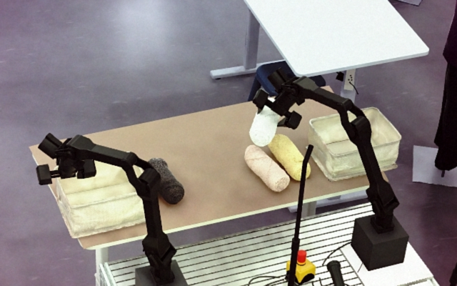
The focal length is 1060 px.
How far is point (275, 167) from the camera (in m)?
3.796
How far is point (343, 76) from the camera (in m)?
4.703
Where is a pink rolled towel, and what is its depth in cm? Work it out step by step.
Pixel: (258, 163)
Opposite edges: (258, 175), (273, 160)
Span in pixels = sqrt((273 - 258)**2 + (175 - 160)**2) = 21 px
Actual span ~ 7.8 cm
Depth = focal length * actual span / span in pixels = 1060 * 7.8 / 21 = 393.7 cm
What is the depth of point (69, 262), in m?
4.752
